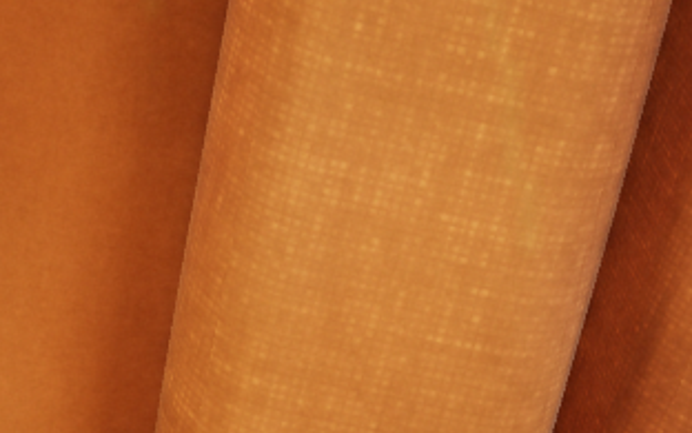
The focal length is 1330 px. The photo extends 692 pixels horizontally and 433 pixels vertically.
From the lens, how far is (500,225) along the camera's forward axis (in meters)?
0.264

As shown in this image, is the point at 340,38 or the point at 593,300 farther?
the point at 593,300

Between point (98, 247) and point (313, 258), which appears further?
point (98, 247)

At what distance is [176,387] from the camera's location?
11.29 inches

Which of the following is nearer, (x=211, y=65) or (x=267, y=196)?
(x=267, y=196)

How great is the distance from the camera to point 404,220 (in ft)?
0.862

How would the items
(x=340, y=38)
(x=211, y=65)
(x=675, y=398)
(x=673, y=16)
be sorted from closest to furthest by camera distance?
(x=340, y=38) → (x=675, y=398) → (x=673, y=16) → (x=211, y=65)

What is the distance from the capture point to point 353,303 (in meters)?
0.268

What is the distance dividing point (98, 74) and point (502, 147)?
0.739ft

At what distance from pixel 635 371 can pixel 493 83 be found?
0.078 m

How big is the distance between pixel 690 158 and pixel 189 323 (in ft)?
0.367

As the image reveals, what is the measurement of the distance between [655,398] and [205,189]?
0.349 ft

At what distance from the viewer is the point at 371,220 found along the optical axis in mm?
263

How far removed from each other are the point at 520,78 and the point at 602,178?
0.095 ft

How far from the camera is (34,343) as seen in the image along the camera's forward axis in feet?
1.604

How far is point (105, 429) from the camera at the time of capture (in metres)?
0.508

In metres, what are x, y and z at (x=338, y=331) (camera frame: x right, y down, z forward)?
(-0.002, 0.023, 0.269)

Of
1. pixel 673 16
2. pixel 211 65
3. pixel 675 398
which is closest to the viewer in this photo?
pixel 675 398

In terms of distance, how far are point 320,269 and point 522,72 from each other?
55 mm

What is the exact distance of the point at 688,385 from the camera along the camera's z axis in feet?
0.920

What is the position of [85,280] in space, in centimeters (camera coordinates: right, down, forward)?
(-9.5, 2.3, 48.1)

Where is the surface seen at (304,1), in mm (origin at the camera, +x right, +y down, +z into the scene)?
(-8, -41, 252)

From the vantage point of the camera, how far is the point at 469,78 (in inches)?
10.03
